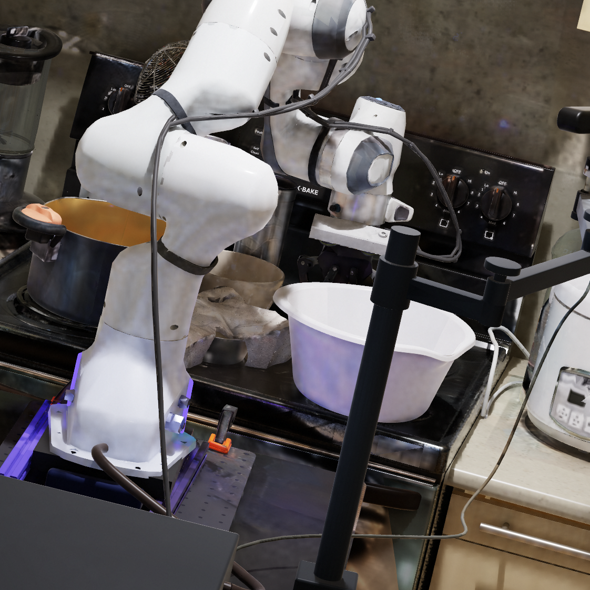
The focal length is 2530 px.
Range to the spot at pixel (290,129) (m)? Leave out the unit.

3.59

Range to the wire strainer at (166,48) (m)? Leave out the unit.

3.91

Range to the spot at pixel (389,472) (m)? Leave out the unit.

3.44

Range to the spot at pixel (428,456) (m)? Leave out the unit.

3.41

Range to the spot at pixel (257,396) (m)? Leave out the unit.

3.45

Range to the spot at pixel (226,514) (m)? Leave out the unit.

3.09

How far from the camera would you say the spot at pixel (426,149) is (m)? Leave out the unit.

3.92

